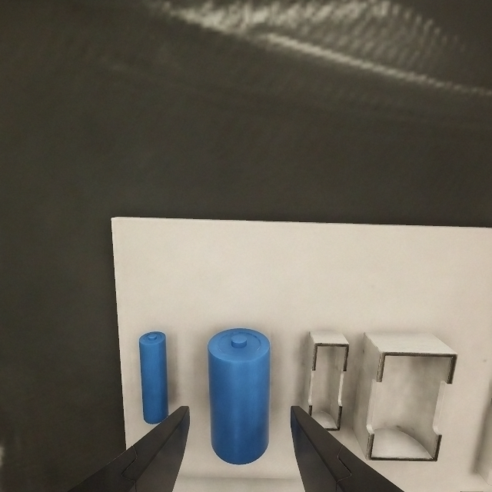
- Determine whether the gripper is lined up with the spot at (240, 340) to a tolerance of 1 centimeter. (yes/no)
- No.
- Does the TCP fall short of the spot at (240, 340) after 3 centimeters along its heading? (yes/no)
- No.
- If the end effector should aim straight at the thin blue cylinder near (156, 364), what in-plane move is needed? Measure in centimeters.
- Left 4.5 centimeters, up 1.3 centimeters.
